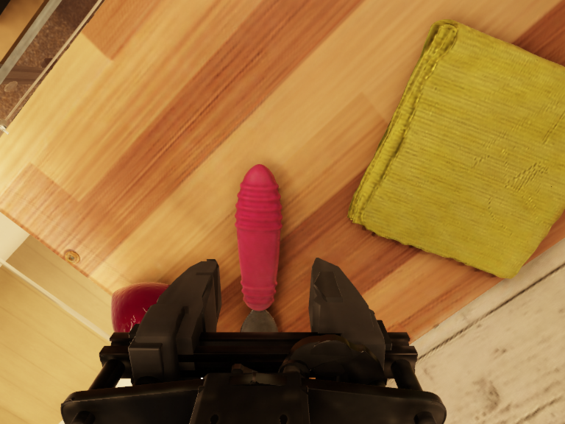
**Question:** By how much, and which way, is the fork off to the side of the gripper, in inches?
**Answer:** left 0.2 inches

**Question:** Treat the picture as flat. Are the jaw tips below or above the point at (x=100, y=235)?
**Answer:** below

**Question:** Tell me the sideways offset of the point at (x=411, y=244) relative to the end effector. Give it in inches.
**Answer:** right 3.0 inches

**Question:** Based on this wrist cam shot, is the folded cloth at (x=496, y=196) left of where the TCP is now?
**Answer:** no

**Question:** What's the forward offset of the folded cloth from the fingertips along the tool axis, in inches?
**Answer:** 1.3 inches

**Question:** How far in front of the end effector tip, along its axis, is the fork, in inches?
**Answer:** 1.0 inches

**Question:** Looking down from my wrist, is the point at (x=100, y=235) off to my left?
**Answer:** yes

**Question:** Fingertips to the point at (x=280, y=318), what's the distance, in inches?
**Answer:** 2.6 inches

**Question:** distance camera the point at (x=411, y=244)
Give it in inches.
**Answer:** 7.1 inches

